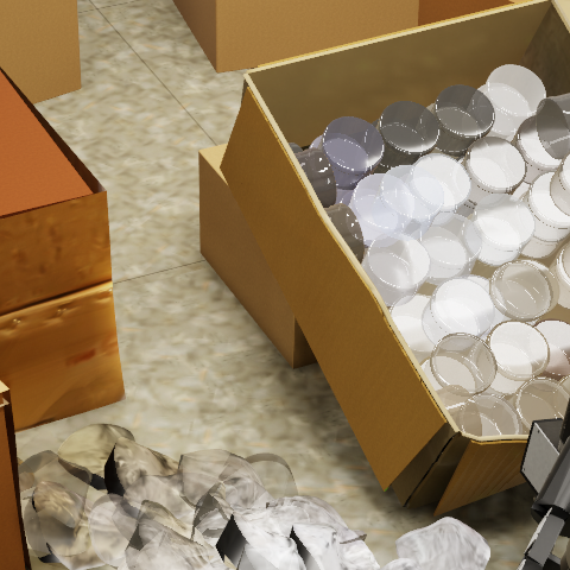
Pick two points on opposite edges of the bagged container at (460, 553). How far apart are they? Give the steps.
Real size ≈ 12.0 cm
Opposite edges: (395, 543), (487, 543)
Size in the image = 487 - 395 = 92 px
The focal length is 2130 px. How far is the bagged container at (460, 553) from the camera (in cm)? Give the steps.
Depth = focal length × real size / size in the image = 2130 × 12.0 / 92 = 277.8 cm
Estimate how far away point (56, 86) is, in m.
3.969
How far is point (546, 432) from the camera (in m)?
2.732
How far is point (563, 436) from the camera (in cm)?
268.0
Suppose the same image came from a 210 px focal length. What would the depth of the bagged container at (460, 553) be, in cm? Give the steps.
Depth = focal length × real size / size in the image = 210 × 12.0 / 92 = 27.4 cm
